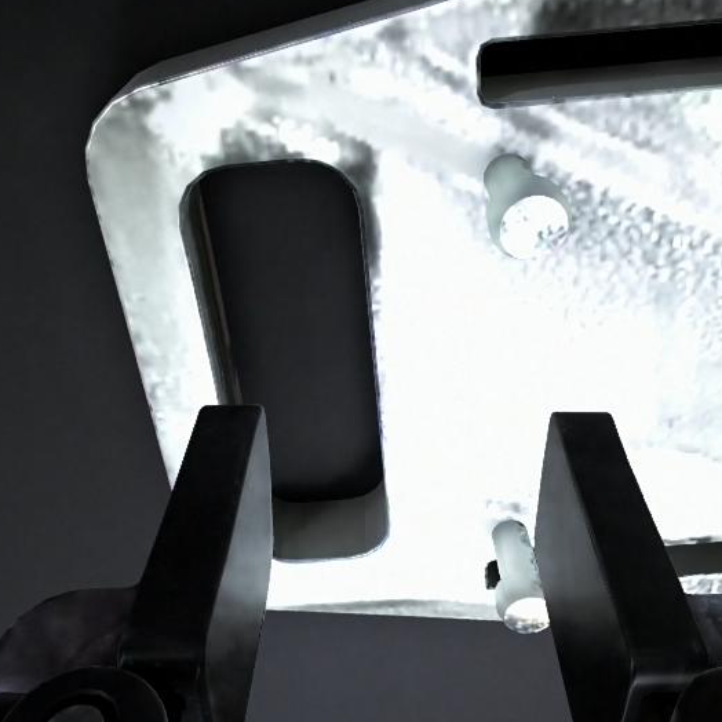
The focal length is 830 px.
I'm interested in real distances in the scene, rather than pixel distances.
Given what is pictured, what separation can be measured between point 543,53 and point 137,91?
71 millimetres

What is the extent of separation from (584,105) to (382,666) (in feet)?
0.532

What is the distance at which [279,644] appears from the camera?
0.224 meters

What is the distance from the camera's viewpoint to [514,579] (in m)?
0.158

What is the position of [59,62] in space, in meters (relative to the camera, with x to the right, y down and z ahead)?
(-0.053, -0.052, 0.147)

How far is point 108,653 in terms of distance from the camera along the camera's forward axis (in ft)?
0.227

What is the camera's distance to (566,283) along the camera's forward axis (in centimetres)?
14.7

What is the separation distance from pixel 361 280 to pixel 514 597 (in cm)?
6.9

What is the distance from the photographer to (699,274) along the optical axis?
147mm

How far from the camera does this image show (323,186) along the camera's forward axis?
15.9 cm

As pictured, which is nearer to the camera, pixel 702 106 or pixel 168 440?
pixel 702 106

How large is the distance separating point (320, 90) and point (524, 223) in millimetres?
40

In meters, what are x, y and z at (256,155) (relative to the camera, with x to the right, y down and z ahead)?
(-0.017, -0.033, 0.135)

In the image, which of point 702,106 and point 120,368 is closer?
point 702,106

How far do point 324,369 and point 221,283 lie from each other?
29 mm

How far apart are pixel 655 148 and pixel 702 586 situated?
105 millimetres

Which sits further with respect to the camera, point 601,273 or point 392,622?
point 392,622

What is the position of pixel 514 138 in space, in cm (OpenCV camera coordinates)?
(2.5, -3.6, 13.4)

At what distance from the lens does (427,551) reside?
0.589 feet

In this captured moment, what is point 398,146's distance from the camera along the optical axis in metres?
0.135

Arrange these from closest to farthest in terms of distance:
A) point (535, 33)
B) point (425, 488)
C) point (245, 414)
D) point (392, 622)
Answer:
point (245, 414) < point (535, 33) < point (425, 488) < point (392, 622)

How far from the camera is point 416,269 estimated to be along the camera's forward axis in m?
0.146

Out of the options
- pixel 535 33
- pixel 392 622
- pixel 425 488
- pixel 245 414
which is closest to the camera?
pixel 245 414
